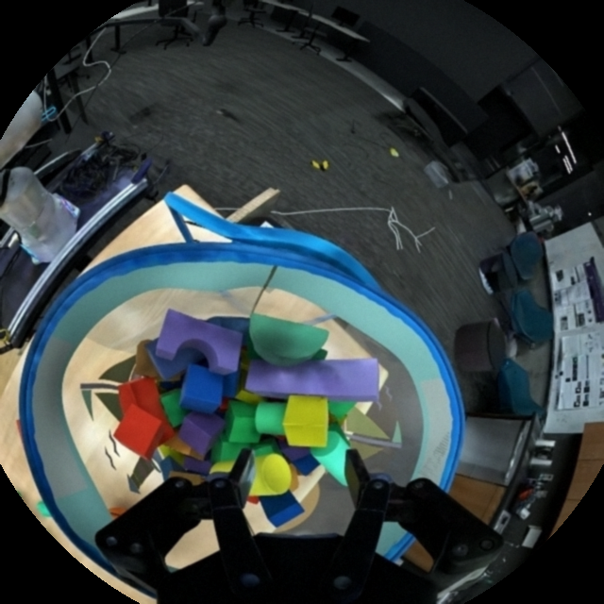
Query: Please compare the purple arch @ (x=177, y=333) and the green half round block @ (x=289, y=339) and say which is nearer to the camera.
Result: purple arch
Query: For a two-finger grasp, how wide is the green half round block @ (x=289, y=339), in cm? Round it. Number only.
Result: 4
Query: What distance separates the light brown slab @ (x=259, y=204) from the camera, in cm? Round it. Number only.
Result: 87
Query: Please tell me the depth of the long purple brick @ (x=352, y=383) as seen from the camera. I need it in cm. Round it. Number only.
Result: 19
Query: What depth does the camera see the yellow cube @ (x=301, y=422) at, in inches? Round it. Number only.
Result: 7
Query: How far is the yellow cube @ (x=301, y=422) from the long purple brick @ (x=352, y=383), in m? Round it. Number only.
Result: 0.06
